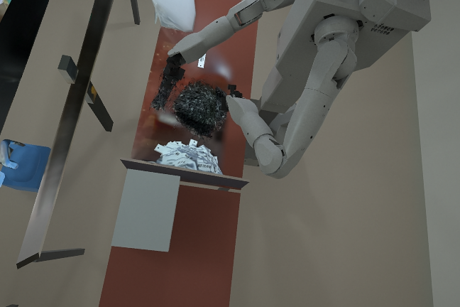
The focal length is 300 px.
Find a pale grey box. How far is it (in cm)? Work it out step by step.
Position in the image: (147, 197)
Endpoints: (139, 248), (152, 172)
Apparent size = √((152 − 139)² + (248 − 172)²) = 77 px
True size ≈ 32.4 cm
Depth = focal length × true size ÷ apparent size = 300 × 32.4 ÷ 77 = 126.2 cm
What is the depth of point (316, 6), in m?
1.01
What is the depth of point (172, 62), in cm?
146.8
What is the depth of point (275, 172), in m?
1.08
